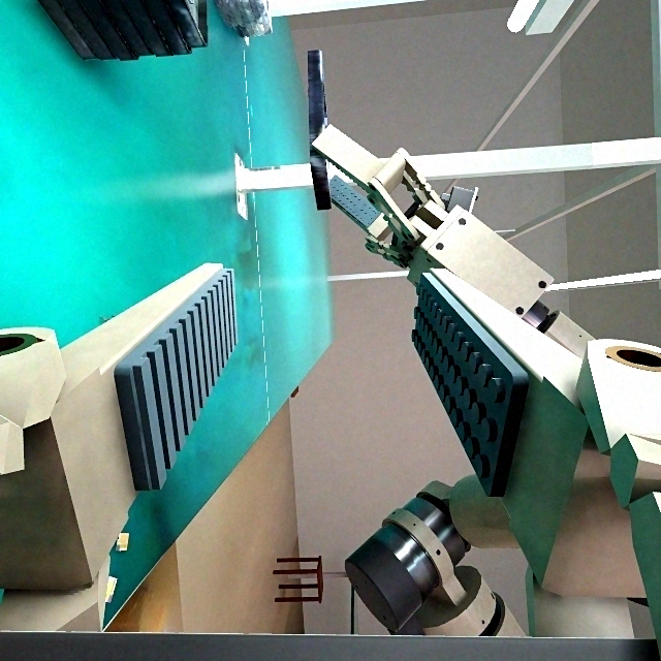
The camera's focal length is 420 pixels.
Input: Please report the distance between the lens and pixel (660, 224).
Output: 75.6 centimetres
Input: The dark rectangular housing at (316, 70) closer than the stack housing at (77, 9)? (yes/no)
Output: No
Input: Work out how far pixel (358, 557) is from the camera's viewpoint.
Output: 41.6 centimetres
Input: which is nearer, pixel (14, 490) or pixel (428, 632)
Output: Pixel (14, 490)
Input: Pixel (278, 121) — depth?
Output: 113.1 centimetres
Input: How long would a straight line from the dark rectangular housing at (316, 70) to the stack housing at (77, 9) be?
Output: 16.8 centimetres
